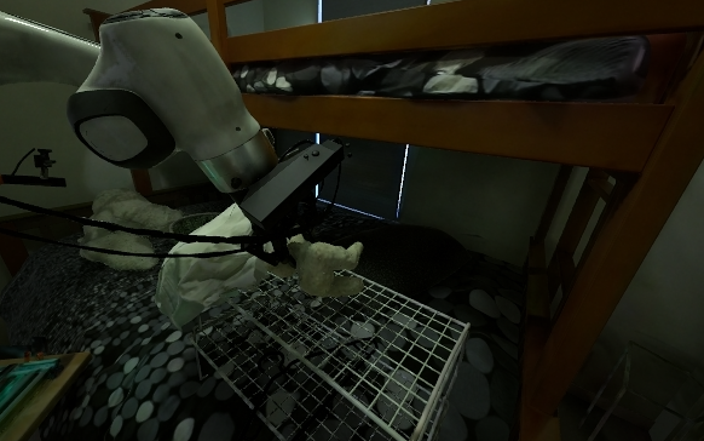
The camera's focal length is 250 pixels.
1. Which is closest to the camera between the surface at (221, 70) and the white teddy bear at (322, 263)?
The surface at (221, 70).
2. Guess how far the wire shelf at (422, 421) is from the lens. (Unit: cm) Round it.
27 centimeters.
3. Report the depth value at the surface at (84, 286). (Unit: cm) Round it.
100 centimeters.
4. How far back from the lens is the surface at (85, 343)? (Unit: cm) Round it.
80 centimeters.
5. The surface at (566, 16): more than 20 centimeters from the lens or not? True or false?
True.
6. Looking at this photo, would you say the surface at (150, 139) is nearer to the camera than the surface at (163, 440)? True or false?
True.
7. Depth estimate for the surface at (330, 325), please. (Unit: cm) Round it.
88 centimeters.
